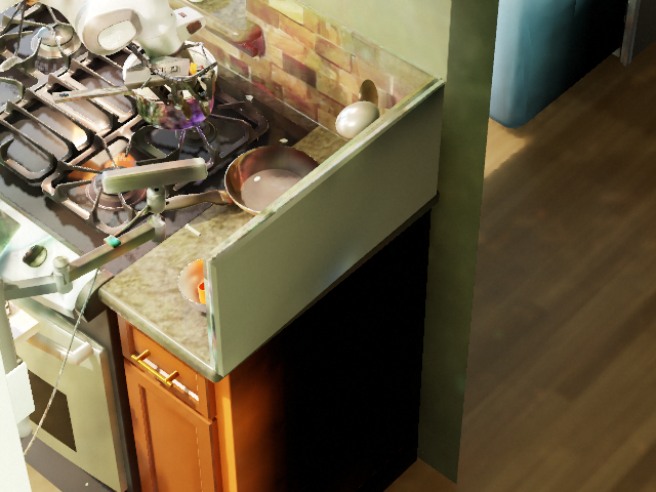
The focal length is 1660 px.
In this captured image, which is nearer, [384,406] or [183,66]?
[183,66]

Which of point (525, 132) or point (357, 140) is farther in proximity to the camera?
point (525, 132)

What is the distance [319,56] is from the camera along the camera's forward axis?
3390mm

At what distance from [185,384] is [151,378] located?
0.375 ft

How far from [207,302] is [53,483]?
1190 mm

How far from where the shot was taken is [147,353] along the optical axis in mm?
3252

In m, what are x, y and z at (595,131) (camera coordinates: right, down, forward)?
(0.784, -0.336, 4.871)

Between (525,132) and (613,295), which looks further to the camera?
(525,132)

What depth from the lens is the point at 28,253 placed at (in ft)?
10.675

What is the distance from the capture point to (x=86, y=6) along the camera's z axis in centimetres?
305.9

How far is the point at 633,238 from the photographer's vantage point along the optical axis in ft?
14.977

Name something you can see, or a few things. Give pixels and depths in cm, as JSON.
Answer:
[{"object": "ladle", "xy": [356, 117], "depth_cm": 309.8}, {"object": "stovetop grate", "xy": [46, 98], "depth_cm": 353.8}]

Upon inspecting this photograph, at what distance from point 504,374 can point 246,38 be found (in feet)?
4.072

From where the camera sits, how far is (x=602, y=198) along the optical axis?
4.675 meters

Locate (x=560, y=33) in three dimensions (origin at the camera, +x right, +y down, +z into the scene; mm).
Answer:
(659, -604, 4708)

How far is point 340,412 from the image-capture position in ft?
11.719

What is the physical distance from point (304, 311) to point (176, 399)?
327mm

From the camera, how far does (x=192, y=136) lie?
3470mm
